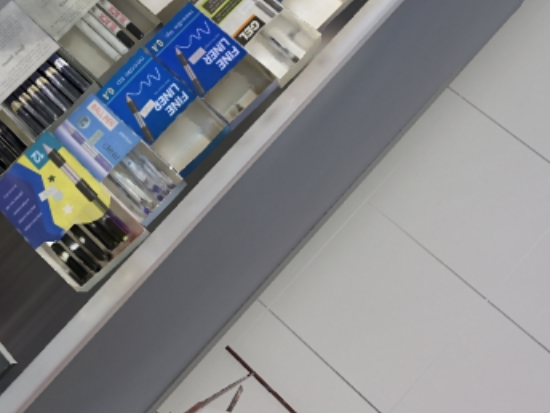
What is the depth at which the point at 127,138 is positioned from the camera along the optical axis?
696 mm

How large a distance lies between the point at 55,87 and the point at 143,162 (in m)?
0.146

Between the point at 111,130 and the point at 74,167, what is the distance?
0.190ft

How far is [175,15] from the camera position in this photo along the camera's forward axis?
722mm

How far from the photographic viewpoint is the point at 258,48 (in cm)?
73.7

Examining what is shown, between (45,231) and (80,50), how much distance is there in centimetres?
22.9

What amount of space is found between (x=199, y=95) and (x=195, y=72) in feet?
0.090

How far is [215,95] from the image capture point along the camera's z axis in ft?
2.389

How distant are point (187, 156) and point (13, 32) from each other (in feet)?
0.844

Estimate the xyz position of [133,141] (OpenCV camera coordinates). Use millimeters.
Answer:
(-159, -73, 694)

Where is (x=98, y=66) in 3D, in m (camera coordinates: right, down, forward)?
(-0.214, -0.169, 0.744)

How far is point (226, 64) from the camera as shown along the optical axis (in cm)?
70.5

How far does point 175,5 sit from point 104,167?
0.686 feet

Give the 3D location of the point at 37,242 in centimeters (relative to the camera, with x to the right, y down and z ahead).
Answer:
(-26.0, 3.9, 67.6)

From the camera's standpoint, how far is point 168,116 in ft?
2.285

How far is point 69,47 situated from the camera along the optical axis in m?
0.752

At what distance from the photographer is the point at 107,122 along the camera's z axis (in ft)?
2.301

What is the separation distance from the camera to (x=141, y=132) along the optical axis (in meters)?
0.697
